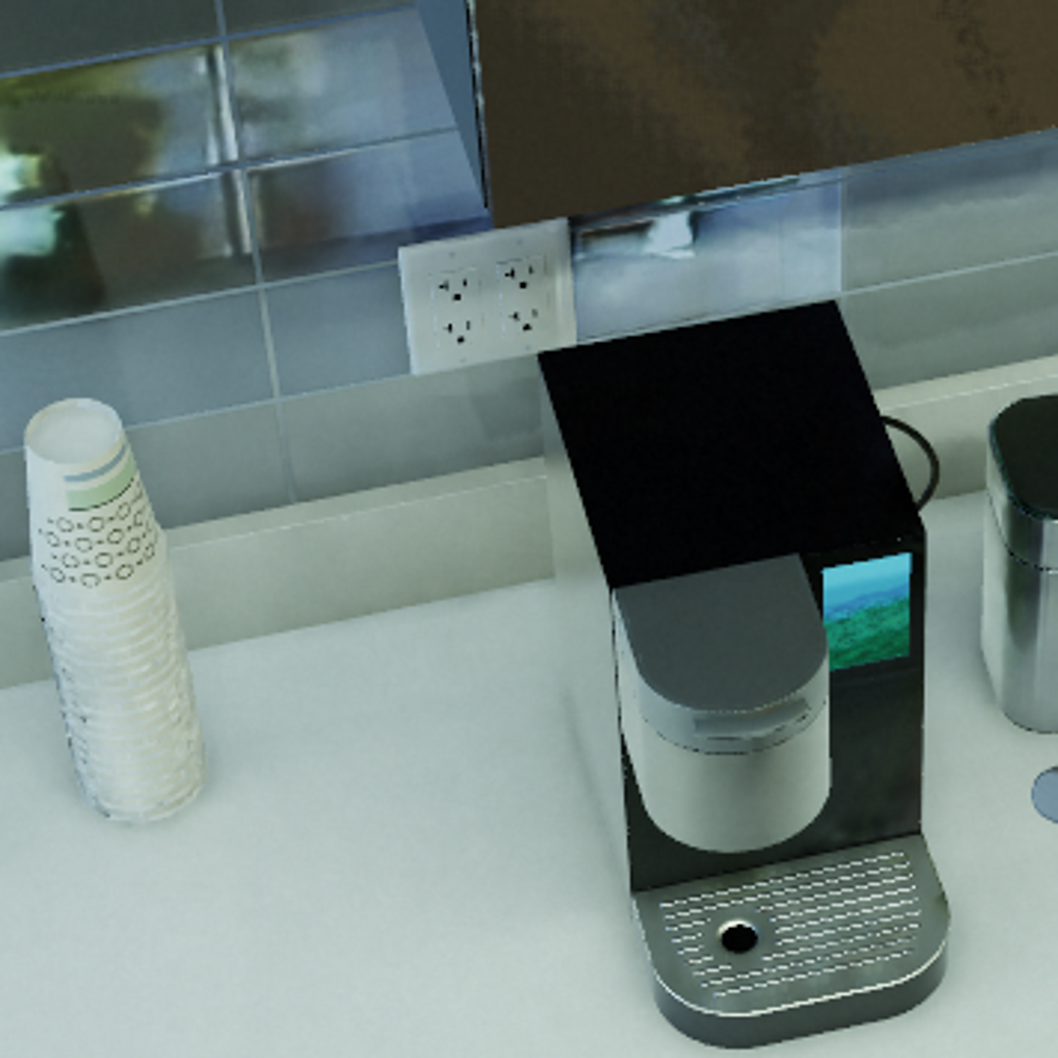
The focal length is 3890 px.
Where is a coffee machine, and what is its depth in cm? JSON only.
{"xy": [783, 640], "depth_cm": 234.0}
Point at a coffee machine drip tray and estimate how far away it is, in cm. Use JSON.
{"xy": [786, 943], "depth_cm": 255.2}
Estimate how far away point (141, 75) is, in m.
2.442
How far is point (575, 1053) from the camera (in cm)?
253.7
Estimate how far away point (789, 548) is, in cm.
240.3
